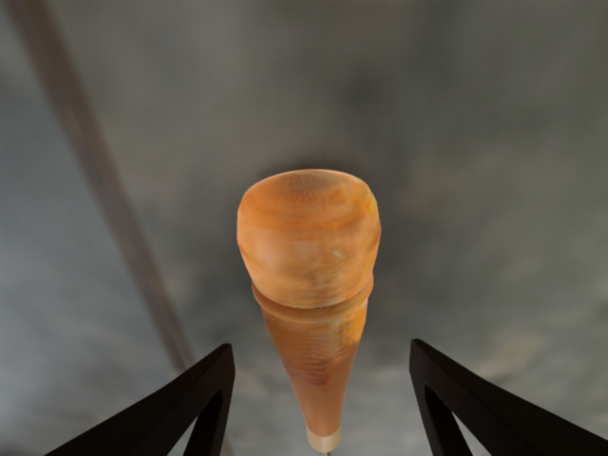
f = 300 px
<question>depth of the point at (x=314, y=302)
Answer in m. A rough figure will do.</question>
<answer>0.07</answer>
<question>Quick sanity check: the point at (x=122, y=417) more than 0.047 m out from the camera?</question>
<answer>Yep</answer>
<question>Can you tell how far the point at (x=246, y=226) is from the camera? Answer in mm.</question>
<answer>69</answer>
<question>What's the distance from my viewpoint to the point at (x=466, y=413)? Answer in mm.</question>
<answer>70</answer>
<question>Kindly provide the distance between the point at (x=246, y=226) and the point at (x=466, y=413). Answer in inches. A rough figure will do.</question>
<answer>3</answer>
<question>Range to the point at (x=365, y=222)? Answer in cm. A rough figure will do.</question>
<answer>7</answer>
